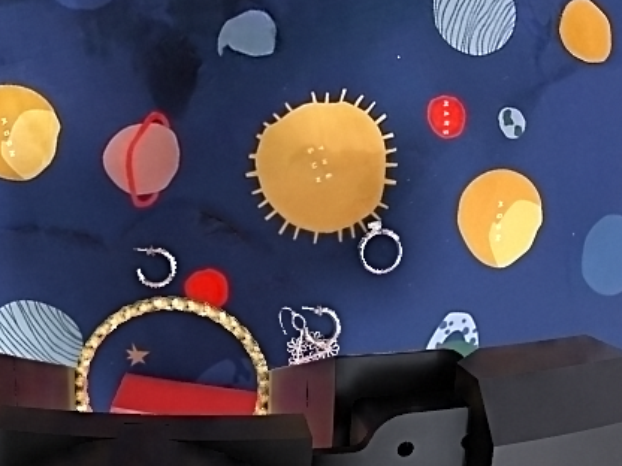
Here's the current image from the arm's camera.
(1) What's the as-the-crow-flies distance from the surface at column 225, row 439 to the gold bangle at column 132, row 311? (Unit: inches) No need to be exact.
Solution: 4
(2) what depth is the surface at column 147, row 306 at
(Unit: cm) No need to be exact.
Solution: 19
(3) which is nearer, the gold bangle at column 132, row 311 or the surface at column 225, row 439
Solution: surface at column 225, row 439
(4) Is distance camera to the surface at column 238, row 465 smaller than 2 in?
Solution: Nope
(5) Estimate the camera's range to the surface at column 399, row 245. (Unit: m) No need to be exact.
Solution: 0.31
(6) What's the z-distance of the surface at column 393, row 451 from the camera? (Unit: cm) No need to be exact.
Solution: 11
